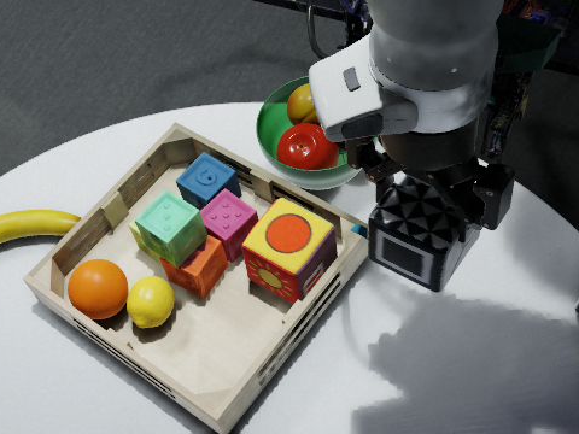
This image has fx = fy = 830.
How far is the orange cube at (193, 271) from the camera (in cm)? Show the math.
Actual size ≈ 7.2 cm
Endpoints: (172, 282), (226, 257)
Size in the image = √((226 − 172)² + (282 − 257)²) = 60 px
Distance = focal length × actual size / size in the image = 830 × 7.2 / 60 = 99.6 cm
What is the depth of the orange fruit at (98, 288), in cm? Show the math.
Actual size ≈ 6.8 cm
Endpoints: (98, 259), (98, 319)
Size in the image = 319 − 259 = 60 px
Distance = focal length × actual size / size in the image = 830 × 6.8 / 60 = 94.1 cm
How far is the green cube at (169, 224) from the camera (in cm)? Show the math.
Actual size ≈ 7.5 cm
Endpoints: (149, 204), (195, 250)
Size in the image = √((195 − 149)² + (250 − 204)²) = 65 px
Distance = focal length × actual size / size in the image = 830 × 7.5 / 65 = 95.8 cm
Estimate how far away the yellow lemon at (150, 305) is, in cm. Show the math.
Actual size ≈ 5.8 cm
Endpoints: (150, 276), (150, 327)
Size in the image = 327 − 276 = 51 px
Distance = focal length × actual size / size in the image = 830 × 5.8 / 51 = 94.4 cm
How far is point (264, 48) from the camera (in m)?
2.251
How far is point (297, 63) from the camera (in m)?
2.201
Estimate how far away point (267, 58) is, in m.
2.228
